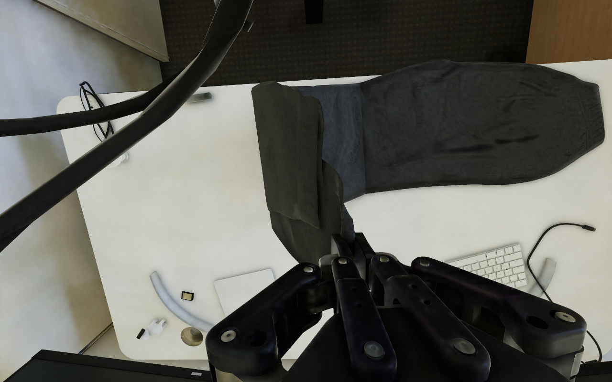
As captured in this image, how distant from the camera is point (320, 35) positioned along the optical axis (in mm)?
1168

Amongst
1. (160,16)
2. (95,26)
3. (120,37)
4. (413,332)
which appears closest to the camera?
(413,332)

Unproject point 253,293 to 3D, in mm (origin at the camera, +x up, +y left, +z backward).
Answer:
(-268, 137, -621)

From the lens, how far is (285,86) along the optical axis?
21.9 cm

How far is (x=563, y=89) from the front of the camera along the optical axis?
1.585ft

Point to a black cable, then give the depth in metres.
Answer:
[586, 227], 0.545 metres

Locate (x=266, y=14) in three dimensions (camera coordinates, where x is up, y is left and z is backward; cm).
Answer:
(86.0, 19.2, -115.8)

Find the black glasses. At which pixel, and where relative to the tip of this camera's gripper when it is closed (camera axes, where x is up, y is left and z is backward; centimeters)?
[88,107], offset (22.4, 50.9, -35.5)

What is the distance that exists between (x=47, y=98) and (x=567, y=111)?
132.3 centimetres

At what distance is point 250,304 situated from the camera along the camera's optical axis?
9.3 centimetres

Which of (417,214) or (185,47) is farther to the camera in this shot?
(185,47)

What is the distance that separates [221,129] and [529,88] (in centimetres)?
65.5

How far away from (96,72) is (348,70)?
1046 millimetres

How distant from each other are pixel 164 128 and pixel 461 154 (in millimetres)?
667

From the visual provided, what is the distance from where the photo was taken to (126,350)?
69.2 cm

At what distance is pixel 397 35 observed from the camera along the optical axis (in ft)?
3.787

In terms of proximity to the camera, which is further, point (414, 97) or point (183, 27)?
point (183, 27)

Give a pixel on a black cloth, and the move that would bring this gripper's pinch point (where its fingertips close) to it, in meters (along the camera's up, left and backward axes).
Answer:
(534, 118), offset (0.192, -0.449, -0.329)

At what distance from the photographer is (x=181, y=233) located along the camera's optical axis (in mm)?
601

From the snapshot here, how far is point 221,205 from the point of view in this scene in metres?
0.580
